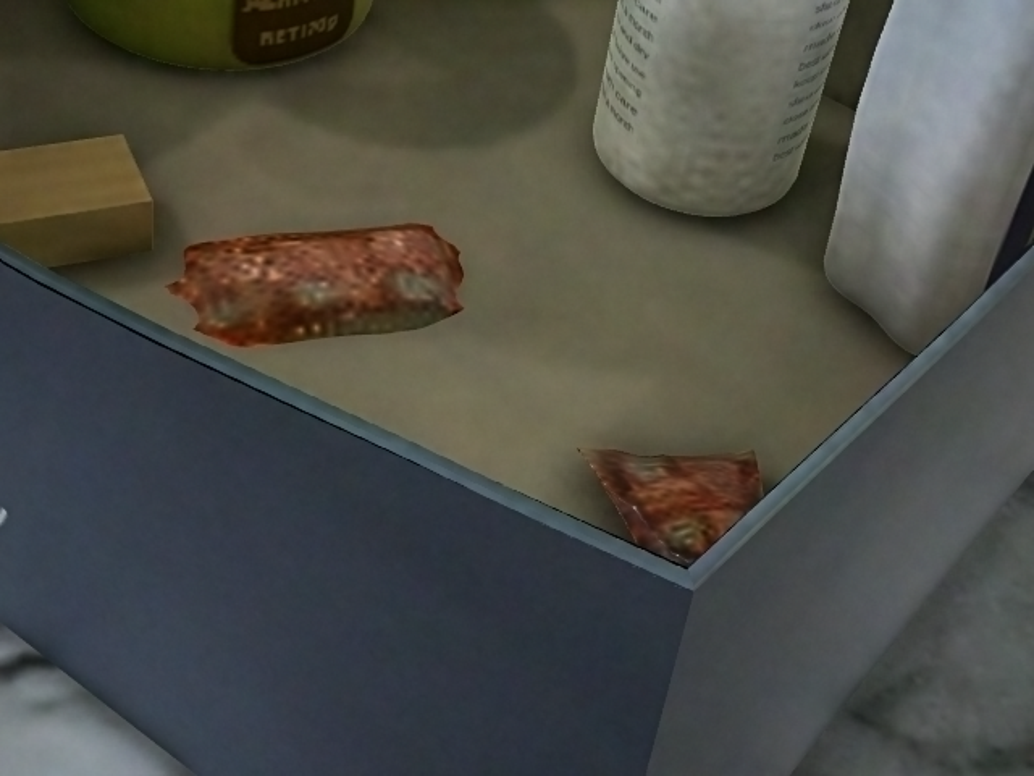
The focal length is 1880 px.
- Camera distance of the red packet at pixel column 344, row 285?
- About 42cm from the camera.
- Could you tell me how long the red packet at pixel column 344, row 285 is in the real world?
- Roughly 6cm.
